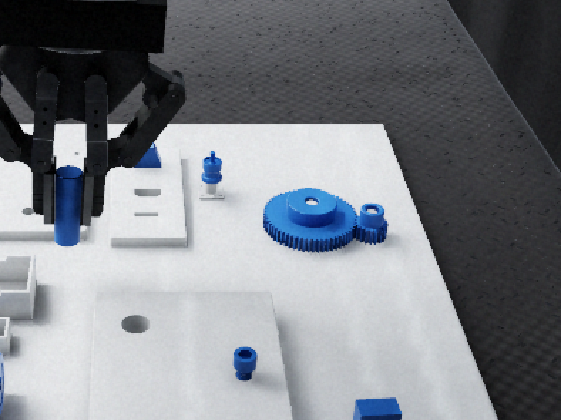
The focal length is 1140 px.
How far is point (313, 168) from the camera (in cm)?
82.9
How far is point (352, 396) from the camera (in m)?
0.62
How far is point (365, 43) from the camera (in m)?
1.03
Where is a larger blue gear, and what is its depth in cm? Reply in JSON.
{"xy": [316, 229], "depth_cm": 74.3}
